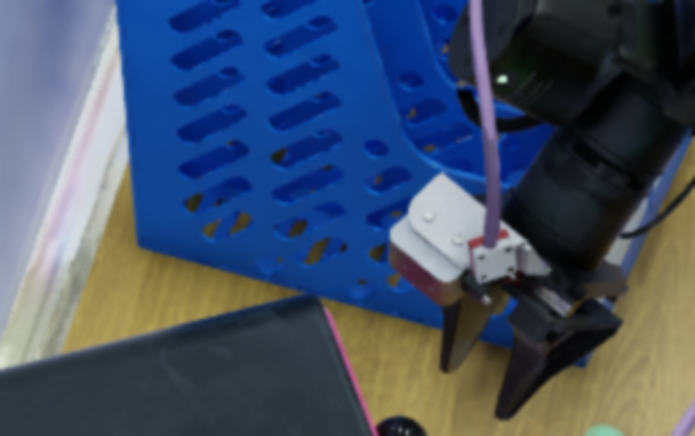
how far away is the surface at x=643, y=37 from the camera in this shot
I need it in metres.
Estimated at 2.55 m.

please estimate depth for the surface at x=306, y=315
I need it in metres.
Close to 2.58 m.

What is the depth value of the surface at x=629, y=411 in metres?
Close to 2.77 m.

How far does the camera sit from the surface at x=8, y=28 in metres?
That's 2.76 m.

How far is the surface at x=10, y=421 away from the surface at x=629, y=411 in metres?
Close to 0.39 m.

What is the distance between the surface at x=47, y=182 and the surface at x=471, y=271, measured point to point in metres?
Estimated: 0.44 m.

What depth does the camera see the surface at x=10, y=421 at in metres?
Estimated at 2.54 m.

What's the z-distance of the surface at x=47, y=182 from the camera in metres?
I'd estimate 2.90 m.

